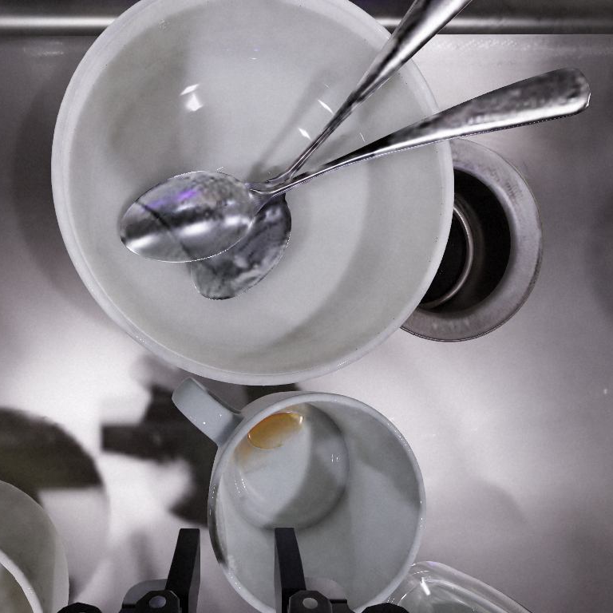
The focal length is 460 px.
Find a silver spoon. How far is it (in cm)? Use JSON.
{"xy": [411, 37], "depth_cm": 18.6}
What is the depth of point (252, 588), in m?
0.18
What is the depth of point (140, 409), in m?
0.24
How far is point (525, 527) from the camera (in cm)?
26.8
